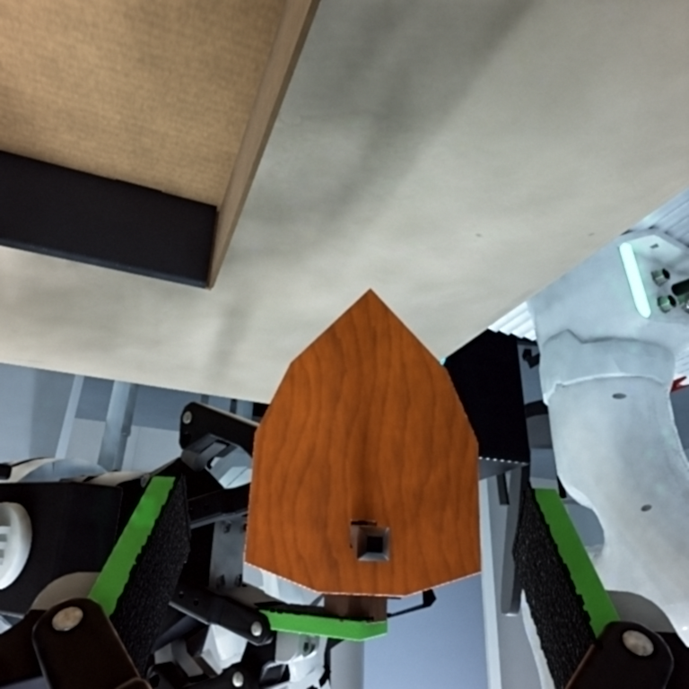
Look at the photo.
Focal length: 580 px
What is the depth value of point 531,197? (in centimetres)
Looks like 33 centimetres.
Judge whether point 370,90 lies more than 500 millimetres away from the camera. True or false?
false
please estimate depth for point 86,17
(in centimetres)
The camera is 23 centimetres from point 86,17.
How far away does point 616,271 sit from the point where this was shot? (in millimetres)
Looks like 557 millimetres.
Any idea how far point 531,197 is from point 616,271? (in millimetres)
I'd say 277 millimetres.
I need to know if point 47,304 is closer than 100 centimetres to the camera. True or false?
true
